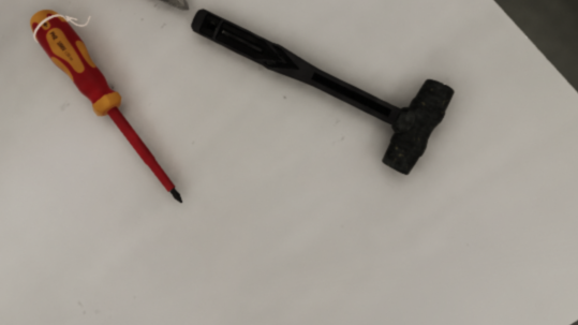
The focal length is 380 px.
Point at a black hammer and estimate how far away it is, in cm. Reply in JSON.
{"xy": [413, 128], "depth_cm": 27.5}
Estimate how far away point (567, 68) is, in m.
0.950
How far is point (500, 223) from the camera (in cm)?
29.0
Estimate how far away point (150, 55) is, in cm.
33.7
